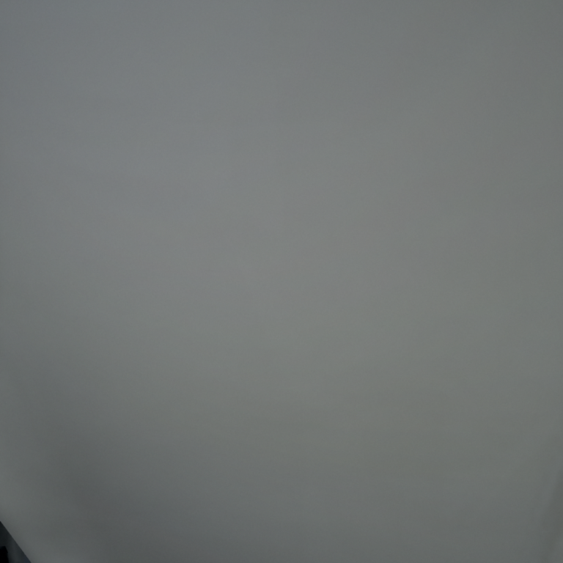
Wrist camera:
The camera is separated from the point at (x=375, y=59) by 29 mm.
Along the camera's viewing axis, the point at (x=329, y=271) is 38 mm out.
The distance of the point at (x=375, y=59) from the point at (x=399, y=22) is about 2 mm.
The point at (x=408, y=53) lies at roughly 28 mm from the camera.
